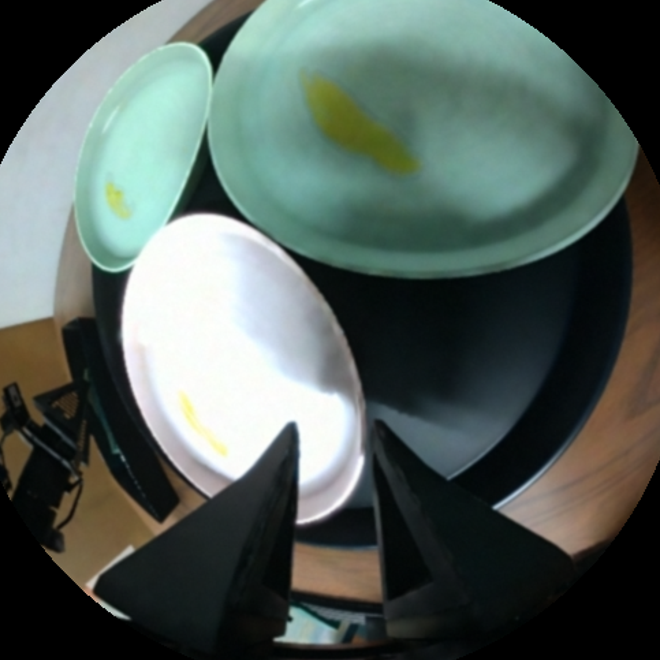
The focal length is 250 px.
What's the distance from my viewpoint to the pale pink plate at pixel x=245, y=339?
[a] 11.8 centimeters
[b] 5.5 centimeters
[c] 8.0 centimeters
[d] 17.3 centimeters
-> a
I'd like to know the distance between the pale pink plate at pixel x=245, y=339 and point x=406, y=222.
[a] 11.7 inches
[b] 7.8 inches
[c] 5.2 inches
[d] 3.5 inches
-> d
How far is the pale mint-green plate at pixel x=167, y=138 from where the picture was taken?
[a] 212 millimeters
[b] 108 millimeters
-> b
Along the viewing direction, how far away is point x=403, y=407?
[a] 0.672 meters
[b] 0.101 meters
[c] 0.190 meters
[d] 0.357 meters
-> b
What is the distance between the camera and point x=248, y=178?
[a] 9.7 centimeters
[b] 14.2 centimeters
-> a
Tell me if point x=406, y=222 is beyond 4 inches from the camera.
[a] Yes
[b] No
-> b
